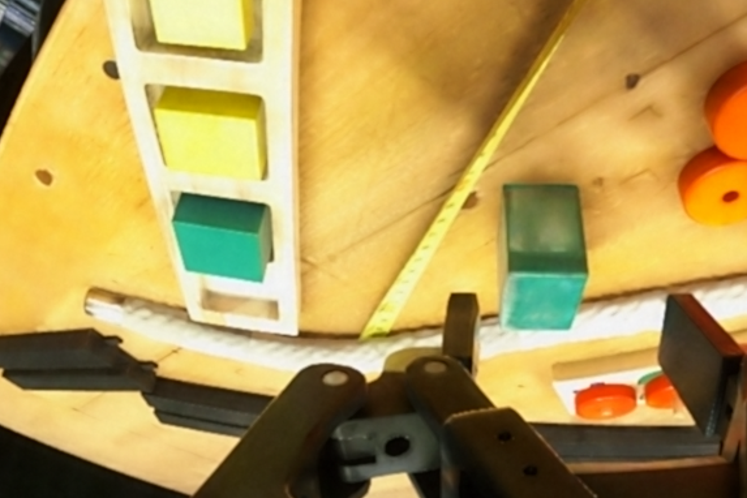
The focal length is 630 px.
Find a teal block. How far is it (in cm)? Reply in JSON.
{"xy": [553, 278], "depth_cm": 19.9}
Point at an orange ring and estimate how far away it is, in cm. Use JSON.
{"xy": [742, 95], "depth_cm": 17.1}
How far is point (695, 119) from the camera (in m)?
0.194
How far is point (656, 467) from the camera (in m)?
0.090
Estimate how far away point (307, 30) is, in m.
0.175
